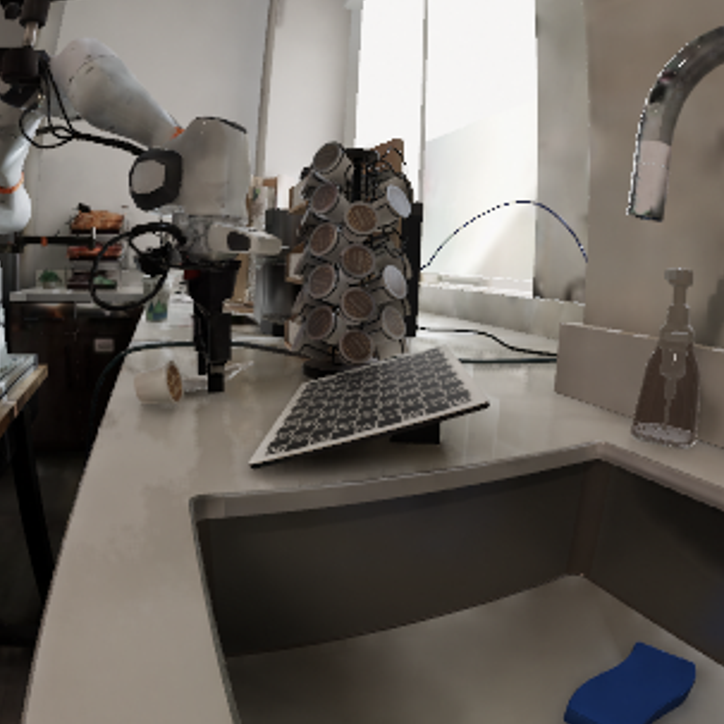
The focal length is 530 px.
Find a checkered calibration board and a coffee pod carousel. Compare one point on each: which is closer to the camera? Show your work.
Checkered calibration board: pixel (366, 409), depth ≈ 47.9 cm
Coffee pod carousel: pixel (350, 154), depth ≈ 74.4 cm
Compare the depths: 47.9 < 74.4
Closer to the camera: checkered calibration board
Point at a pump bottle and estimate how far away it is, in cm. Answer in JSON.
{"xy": [667, 395], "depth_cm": 47.9}
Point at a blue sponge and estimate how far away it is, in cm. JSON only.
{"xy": [648, 675], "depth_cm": 33.5}
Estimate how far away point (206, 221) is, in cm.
60.7
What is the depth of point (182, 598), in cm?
23.0
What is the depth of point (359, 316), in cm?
71.2
